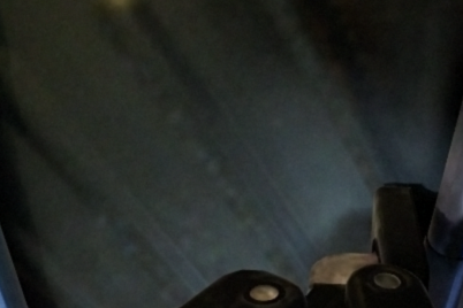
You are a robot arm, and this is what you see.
Lateral shift needed to align the end effector with the point at column 162, row 289?

From here, 65mm to the left.

What's the vertical misalignment between the gripper heading and the point at column 162, row 289, seen in the wrist cam?

24mm down in the tool frame.

What advance is still needed to bring the fingertips level with the point at column 162, row 289?

Close to 16mm.

